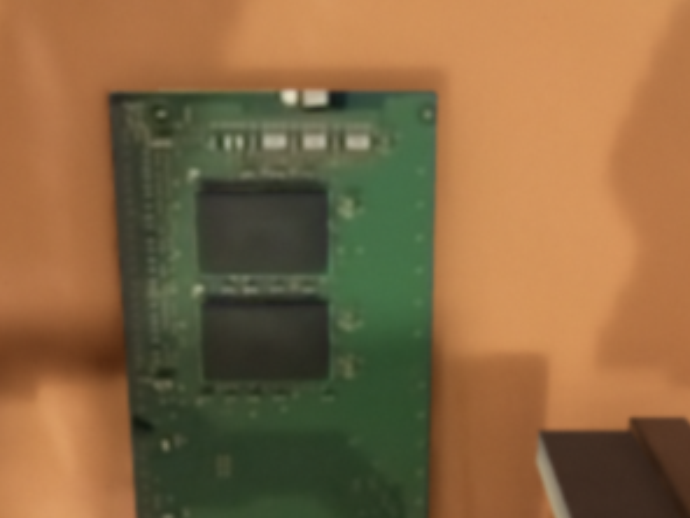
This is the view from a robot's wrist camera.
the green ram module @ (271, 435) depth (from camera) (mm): 104
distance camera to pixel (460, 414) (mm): 106
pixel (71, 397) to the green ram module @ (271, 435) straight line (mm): 20
